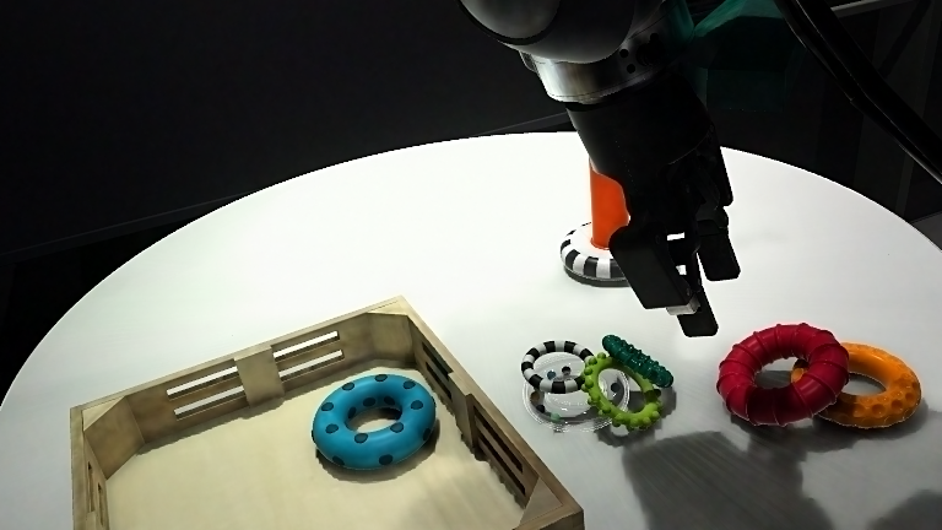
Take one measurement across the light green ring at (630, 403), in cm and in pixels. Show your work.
True size ≈ 6.6 cm
Opposite edges: (584, 370), (656, 421)
Size in pixels = sqrt((656 - 584)^2 + (421 - 370)^2) = 88 px
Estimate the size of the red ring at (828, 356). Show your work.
True size ≈ 8.9 cm
Opposite edges: (718, 378), (847, 372)
Size in pixels = sqrt((847 - 718)^2 + (378 - 372)^2) = 129 px
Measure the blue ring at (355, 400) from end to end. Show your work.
True size ≈ 9.7 cm
Opposite edges: (314, 442), (435, 401)
Size in pixels = sqrt((435 - 314)^2 + (442 - 401)^2) = 128 px
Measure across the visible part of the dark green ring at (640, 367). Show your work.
True size ≈ 6.4 cm
Opposite edges: (603, 338), (671, 385)
Size in pixels = sqrt((671 - 603)^2 + (385 - 338)^2) = 83 px
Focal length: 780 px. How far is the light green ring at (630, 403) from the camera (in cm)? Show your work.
Depth = focal length * true size / size in pixels = 780 * 6.6 / 88 = 58.5 cm
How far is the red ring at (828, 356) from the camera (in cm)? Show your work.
Depth = focal length * true size / size in pixels = 780 * 8.9 / 129 = 53.8 cm
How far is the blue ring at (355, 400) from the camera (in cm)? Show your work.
Depth = focal length * true size / size in pixels = 780 * 9.7 / 128 = 59.1 cm
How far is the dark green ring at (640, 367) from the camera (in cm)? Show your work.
Depth = focal length * true size / size in pixels = 780 * 6.4 / 83 = 60.1 cm
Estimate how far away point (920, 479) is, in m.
0.52
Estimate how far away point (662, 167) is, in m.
0.46
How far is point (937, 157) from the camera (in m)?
0.19
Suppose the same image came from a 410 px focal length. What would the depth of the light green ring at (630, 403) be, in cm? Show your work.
Depth = focal length * true size / size in pixels = 410 * 6.6 / 88 = 30.8 cm
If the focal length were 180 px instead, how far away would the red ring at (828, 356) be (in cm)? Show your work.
Depth = focal length * true size / size in pixels = 180 * 8.9 / 129 = 12.4 cm
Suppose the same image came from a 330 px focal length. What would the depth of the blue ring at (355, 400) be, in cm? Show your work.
Depth = focal length * true size / size in pixels = 330 * 9.7 / 128 = 25.0 cm
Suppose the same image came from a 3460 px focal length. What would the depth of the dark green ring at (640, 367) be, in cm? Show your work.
Depth = focal length * true size / size in pixels = 3460 * 6.4 / 83 = 266.8 cm
